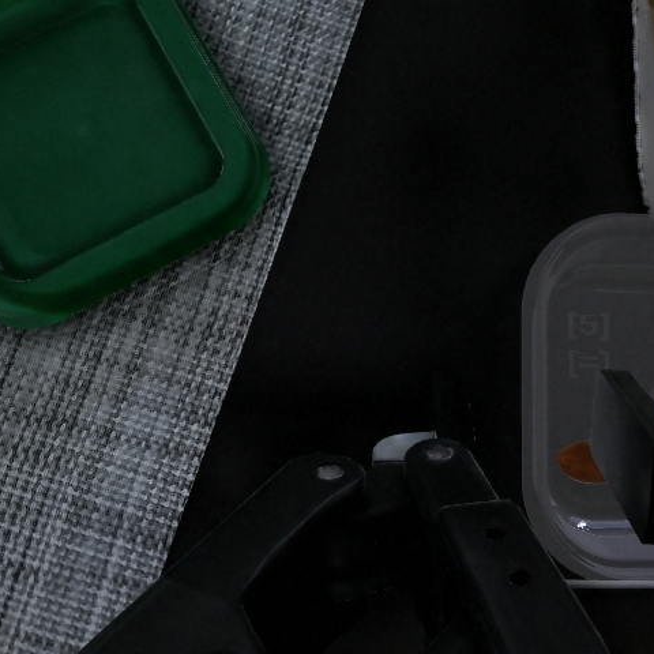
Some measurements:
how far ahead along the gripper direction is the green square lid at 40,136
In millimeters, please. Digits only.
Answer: 52
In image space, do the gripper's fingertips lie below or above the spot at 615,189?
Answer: below
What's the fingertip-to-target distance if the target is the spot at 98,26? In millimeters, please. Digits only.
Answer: 157
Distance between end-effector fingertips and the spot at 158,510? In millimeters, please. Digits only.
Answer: 101
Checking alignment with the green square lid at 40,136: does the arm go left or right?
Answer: left
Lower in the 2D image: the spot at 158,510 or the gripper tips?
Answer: the spot at 158,510
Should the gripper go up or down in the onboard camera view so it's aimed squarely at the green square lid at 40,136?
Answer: up
